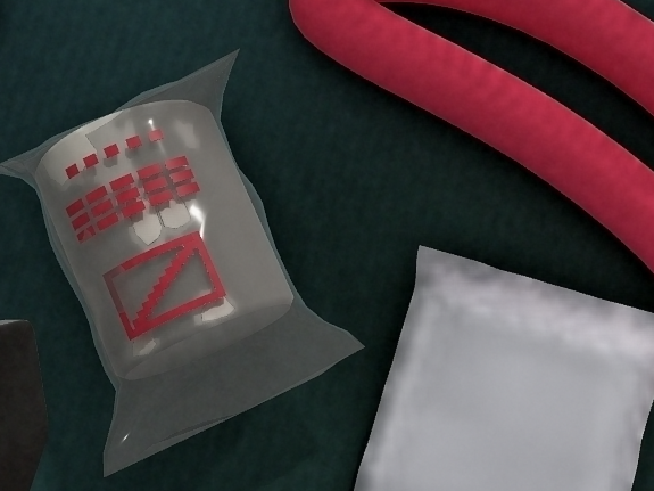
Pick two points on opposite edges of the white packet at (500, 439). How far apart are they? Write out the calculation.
Actual span: about 4.9 cm
Edges: (378, 406), (634, 477)
Apparent span = sqrt((634 - 378)^2 + (477 - 406)^2) = 266 px
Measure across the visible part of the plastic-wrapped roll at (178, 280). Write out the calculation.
Actual span: about 5.9 cm
Edges: (108, 114), (235, 415)
Apparent span = sqrt((235 - 108)^2 + (415 - 114)^2) = 327 px
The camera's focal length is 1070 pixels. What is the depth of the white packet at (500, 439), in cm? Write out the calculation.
Depth = focal length * actual span / apparent span = 1070 * 4.9 / 266 = 19.7 cm
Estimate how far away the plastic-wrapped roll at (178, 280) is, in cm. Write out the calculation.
Depth = focal length * actual span / apparent span = 1070 * 5.9 / 327 = 19.3 cm
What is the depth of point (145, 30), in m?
0.229
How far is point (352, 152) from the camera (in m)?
0.224
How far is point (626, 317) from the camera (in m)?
0.208
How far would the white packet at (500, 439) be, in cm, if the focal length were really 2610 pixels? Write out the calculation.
Depth = focal length * actual span / apparent span = 2610 * 4.9 / 266 = 48.1 cm
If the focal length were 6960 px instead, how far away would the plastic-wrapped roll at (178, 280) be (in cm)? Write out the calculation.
Depth = focal length * actual span / apparent span = 6960 * 5.9 / 327 = 125.6 cm
